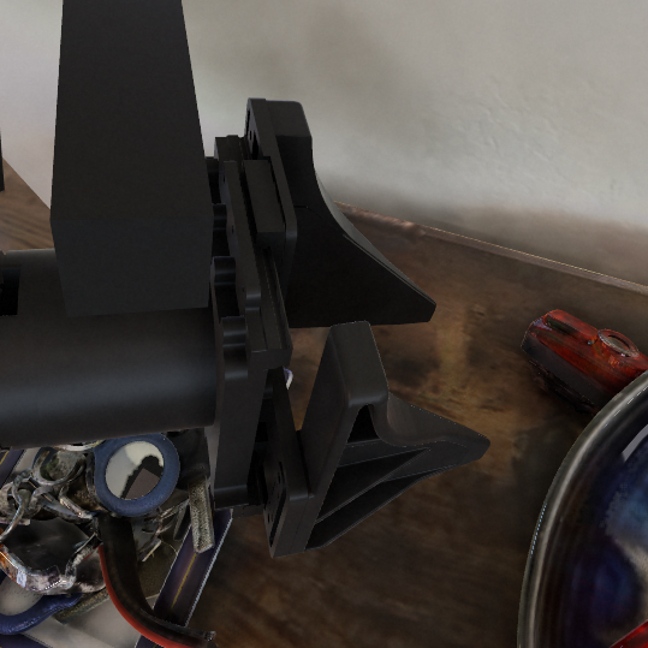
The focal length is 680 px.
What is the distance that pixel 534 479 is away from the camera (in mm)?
314

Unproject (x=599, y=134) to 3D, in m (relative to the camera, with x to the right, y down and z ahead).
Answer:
(0.116, -0.080, 0.272)

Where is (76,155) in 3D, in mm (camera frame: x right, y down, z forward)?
(-42, -29, 117)

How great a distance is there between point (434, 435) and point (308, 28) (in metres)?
0.20

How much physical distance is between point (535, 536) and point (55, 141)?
0.22 metres

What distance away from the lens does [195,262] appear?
0.12 meters

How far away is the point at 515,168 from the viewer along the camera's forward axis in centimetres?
31.7

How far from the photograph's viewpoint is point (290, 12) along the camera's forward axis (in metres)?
0.30

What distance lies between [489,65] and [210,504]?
228 millimetres

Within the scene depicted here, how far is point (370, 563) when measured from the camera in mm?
317

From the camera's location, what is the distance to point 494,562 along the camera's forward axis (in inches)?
11.92

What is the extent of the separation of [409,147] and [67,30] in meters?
0.23

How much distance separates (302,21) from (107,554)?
247mm

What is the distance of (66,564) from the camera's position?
0.31m

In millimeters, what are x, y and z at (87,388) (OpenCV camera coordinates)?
(-61, 16, 185)

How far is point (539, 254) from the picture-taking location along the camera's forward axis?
0.37 m

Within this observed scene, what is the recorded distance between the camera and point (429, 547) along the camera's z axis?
31.3 centimetres
